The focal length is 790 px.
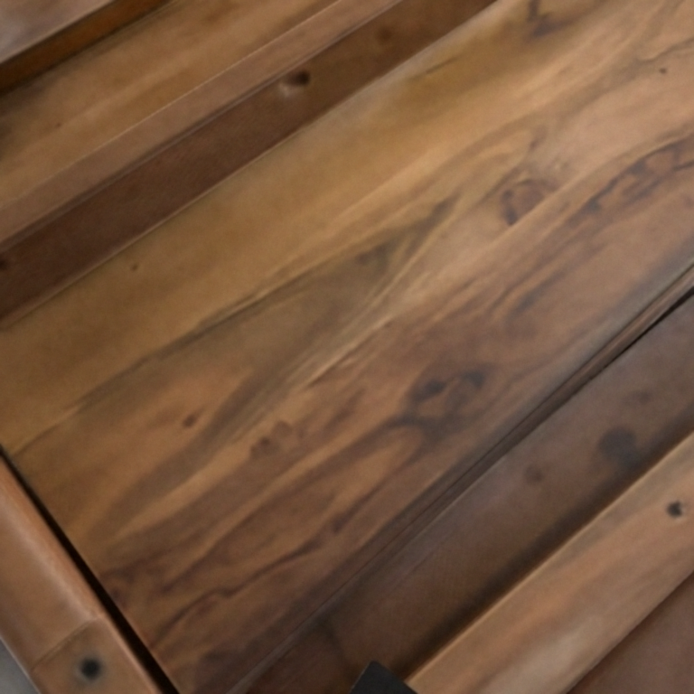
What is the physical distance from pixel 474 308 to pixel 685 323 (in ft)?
0.359

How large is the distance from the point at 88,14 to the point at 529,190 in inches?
8.73

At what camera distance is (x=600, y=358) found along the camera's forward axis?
333 mm

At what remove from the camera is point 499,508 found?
1.058 feet

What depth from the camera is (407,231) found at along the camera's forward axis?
0.341 m

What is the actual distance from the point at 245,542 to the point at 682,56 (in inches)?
12.22

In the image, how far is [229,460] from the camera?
295 millimetres

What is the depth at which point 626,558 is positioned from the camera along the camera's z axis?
0.293 metres

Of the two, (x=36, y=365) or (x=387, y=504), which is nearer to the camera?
(x=387, y=504)

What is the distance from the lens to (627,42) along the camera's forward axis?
39.3 centimetres

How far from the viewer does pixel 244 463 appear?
0.294 m

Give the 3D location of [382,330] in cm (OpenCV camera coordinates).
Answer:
(1.4, -0.7, 31.9)

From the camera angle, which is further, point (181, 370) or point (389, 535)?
point (181, 370)

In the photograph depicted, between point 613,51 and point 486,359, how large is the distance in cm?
18.5

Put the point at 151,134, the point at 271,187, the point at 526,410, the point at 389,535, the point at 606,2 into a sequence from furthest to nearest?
the point at 606,2
the point at 271,187
the point at 151,134
the point at 526,410
the point at 389,535

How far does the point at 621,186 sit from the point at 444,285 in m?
0.096

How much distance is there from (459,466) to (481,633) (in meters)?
0.058

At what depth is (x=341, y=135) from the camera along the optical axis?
366 millimetres

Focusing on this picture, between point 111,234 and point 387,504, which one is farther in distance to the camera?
point 111,234

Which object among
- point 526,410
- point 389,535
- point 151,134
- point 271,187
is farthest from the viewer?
point 271,187

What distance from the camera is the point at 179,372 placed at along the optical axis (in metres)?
0.311

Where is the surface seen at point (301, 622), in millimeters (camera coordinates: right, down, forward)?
(-15, 93, 269)

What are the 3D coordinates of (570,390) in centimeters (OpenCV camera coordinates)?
(9.5, 1.9, 33.9)
